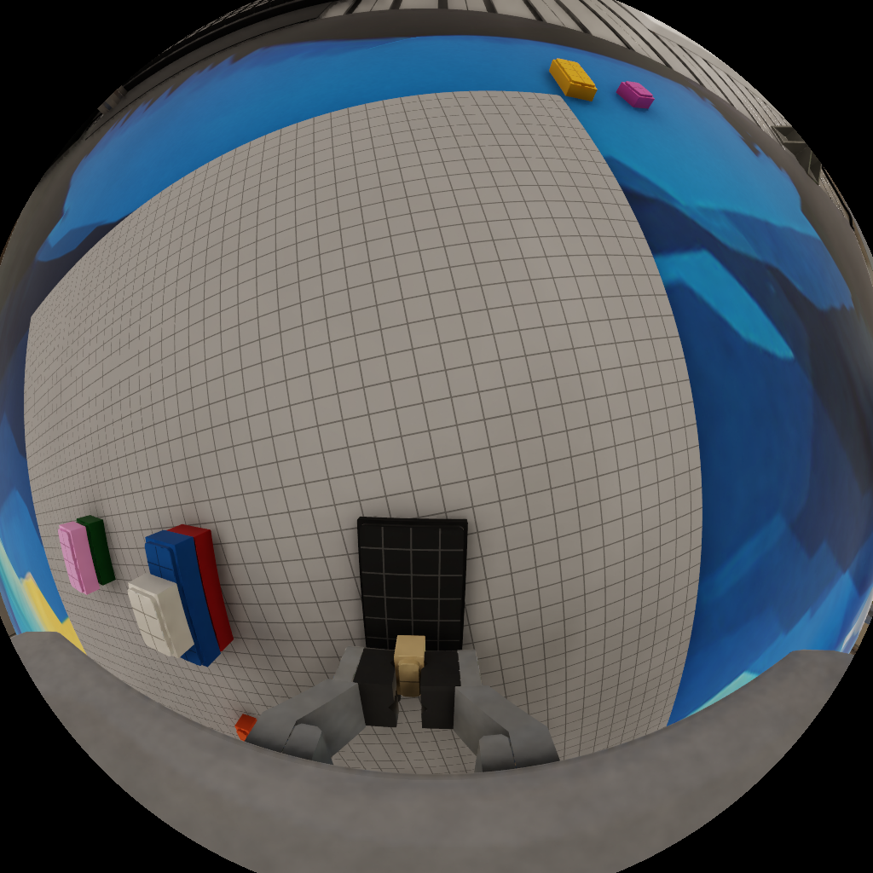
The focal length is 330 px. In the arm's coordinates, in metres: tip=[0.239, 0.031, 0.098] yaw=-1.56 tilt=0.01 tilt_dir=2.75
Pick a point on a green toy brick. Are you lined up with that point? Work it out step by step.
Green toy brick: pixel (101, 563)
Where the gripper would land: (414, 645)
Gap right in the picture ≈ -0.154 m
Gap up in the picture ≈ 0.005 m
Picture right, in the arm's axes = (cos(yaw), sin(yaw)) = (cos(-1.56), sin(-1.56)) = (0.011, -1.000)
Picture up, in the arm's axes = (-sin(yaw), cos(yaw)) = (1.000, 0.011)
Move = gap right × picture right + gap up × picture up = -0.154 × (0.011, -1.000) + 0.005 × (1.000, 0.011) = (0.003, 0.154) m
Goal = tip + move = (0.239, 0.031) + (0.003, 0.154) = (0.242, 0.185) m
Length of the move = √(0.003² + 0.154²) = 0.154 m
Lined up (within 0.02 m)? 0.154 ≥ 0.02, so no
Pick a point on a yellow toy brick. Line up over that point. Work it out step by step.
Yellow toy brick: pixel (571, 93)
Where the gripper would land: (414, 645)
Gap right in the picture ≈ 0.076 m
Gap up in the picture ≈ 0.241 m
Picture right, in the arm's axes = (cos(yaw), sin(yaw)) = (cos(-1.56), sin(-1.56)) = (0.011, -1.000)
Picture up, in the arm's axes = (-sin(yaw), cos(yaw)) = (1.000, 0.011)
Move = gap right × picture right + gap up × picture up = 0.076 × (0.011, -1.000) + 0.241 × (1.000, 0.011) = (0.242, -0.073) m
Goal = tip + move = (0.239, 0.031) + (0.242, -0.073) = (0.481, -0.042) m
Length of the move = √(0.242² + (-0.073)²) = 0.253 m
Lined up to begin with (within 0.02 m)? 0.253 ≥ 0.02, so no
